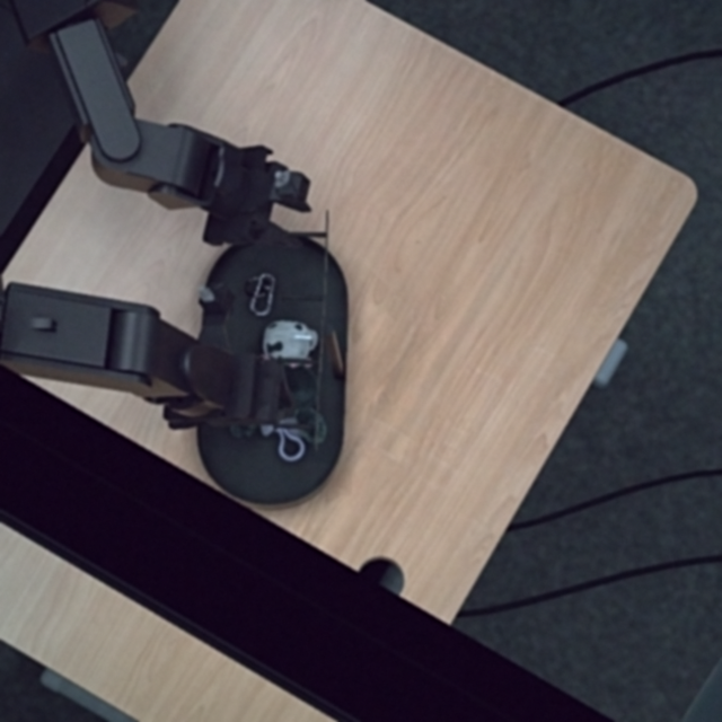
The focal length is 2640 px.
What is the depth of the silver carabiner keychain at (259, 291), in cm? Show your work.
Physical size ≈ 4.3 cm
Edge pixels: (259, 276), (259, 317)
Size in pixels = 317 − 276 = 41 px
Depth = focal length × physical size / size in pixels = 2640 × 4.3 / 41 = 276.9 cm
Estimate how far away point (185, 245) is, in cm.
281.2
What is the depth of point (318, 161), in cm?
283.6
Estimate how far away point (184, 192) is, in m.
2.63
